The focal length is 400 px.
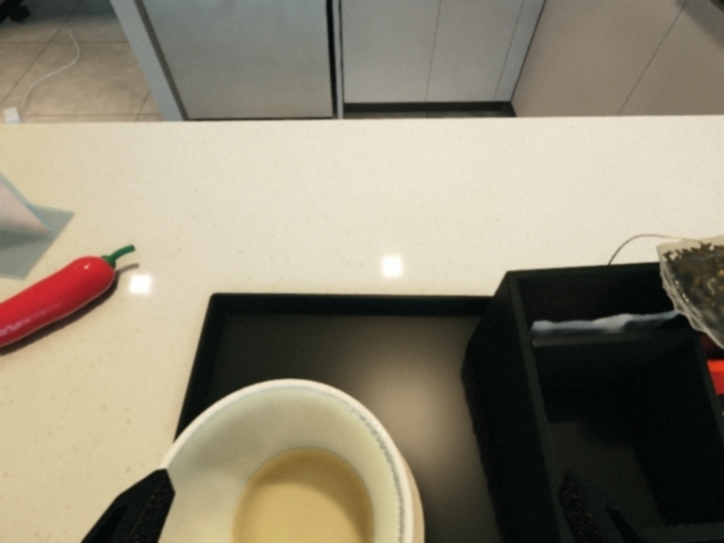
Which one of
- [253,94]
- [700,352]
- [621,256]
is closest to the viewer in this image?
[700,352]

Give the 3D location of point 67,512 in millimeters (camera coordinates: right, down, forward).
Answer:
(-159, 130, 219)

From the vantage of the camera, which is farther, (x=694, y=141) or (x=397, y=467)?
(x=694, y=141)

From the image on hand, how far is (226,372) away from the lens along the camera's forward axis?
25.8 centimetres

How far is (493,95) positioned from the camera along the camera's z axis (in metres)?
1.60

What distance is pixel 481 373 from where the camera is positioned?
0.802 ft

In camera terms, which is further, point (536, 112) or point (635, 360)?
point (536, 112)

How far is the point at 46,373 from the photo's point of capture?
262mm

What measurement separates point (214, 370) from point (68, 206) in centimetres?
21.2

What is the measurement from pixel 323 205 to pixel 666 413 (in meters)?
0.27

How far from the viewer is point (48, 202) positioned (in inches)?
13.62

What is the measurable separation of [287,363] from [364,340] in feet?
0.17

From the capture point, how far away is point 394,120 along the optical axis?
41.4 cm

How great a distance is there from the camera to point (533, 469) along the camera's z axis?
0.18 m

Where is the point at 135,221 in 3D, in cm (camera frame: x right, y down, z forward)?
(-18.8, -4.2, 33.5)

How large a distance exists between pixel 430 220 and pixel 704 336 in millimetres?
195

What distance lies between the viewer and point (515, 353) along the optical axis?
0.19 metres
